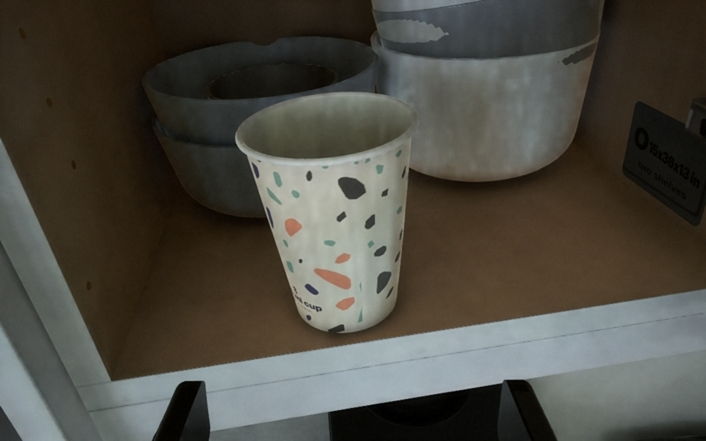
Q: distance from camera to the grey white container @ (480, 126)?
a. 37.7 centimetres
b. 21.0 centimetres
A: a.
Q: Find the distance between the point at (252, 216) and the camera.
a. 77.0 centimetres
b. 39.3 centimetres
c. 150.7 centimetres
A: b.
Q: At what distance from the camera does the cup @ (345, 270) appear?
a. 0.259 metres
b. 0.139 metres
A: a.
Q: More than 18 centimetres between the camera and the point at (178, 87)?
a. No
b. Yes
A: b.
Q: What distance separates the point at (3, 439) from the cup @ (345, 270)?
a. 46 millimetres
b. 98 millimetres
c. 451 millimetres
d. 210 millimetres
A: d.
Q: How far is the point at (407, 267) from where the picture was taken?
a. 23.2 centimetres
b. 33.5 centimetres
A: b.
